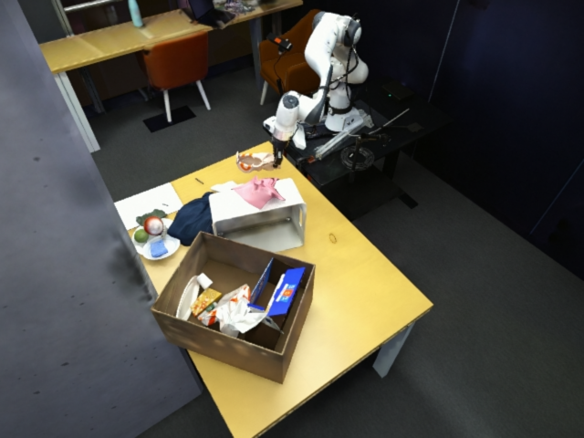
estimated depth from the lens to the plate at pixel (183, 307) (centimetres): 149
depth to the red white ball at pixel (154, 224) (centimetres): 177
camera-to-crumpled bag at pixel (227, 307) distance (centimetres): 141
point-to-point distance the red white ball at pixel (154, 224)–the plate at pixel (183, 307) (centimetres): 46
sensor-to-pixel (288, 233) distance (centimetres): 187
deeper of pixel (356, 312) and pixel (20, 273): pixel (356, 312)
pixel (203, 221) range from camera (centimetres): 181
